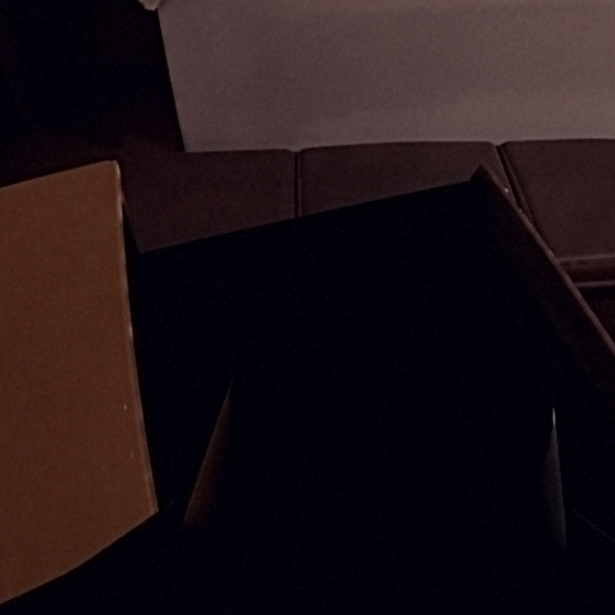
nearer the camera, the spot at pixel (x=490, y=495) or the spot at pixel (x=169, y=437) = spot at pixel (x=490, y=495)
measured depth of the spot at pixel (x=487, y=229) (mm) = 460
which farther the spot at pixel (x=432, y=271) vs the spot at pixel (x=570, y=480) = spot at pixel (x=432, y=271)
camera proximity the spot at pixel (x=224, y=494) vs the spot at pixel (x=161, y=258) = spot at pixel (x=224, y=494)
